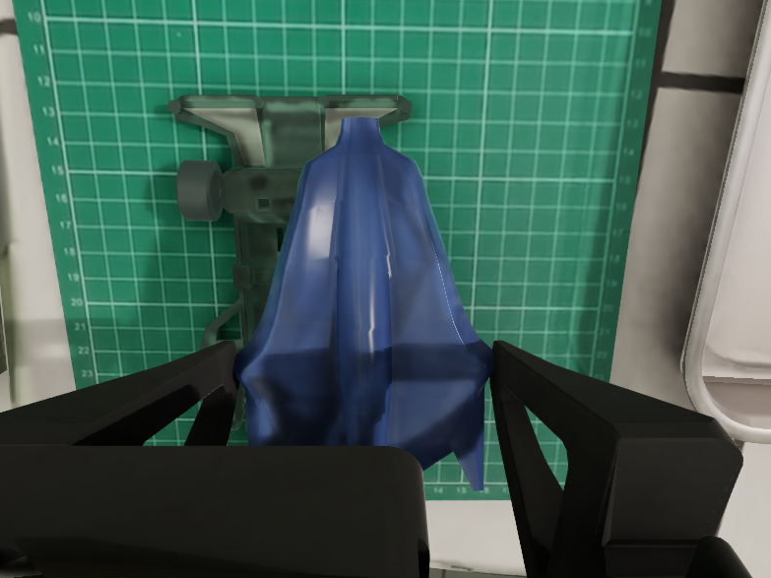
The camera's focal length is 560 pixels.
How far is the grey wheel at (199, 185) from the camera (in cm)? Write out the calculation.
Real span ~ 2.1 cm
Edge pixels: (199, 159), (199, 220)
Span in pixels = 220 - 159 = 61 px
Distance from the camera = focal length * real span / span in pixels = 560 * 2.1 / 61 = 19.3 cm
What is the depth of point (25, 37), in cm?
19.3
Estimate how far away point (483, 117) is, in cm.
20.3
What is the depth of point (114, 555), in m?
0.070
